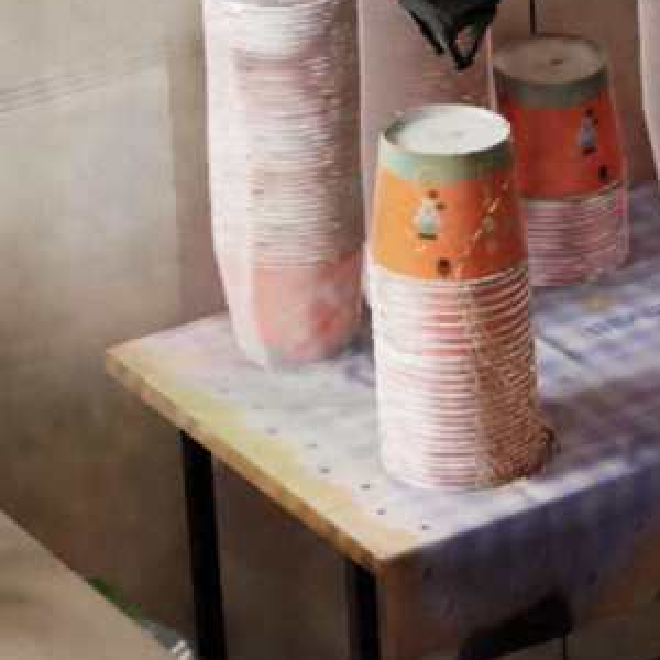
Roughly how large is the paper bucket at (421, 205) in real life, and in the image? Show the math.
Actual size ≈ 14.6 cm
Edge pixels: (374, 198), (518, 198)
Size in the image = 518 - 374 = 144 px
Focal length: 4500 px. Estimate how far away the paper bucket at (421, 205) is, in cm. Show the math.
Distance = focal length · actual size / size in the image = 4500 · 14.6 / 144 = 456.2 cm
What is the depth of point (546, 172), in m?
4.980
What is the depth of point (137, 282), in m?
4.925
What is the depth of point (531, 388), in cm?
461.9
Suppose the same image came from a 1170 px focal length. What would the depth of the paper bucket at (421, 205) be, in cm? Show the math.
Distance = focal length · actual size / size in the image = 1170 · 14.6 / 144 = 118.6 cm
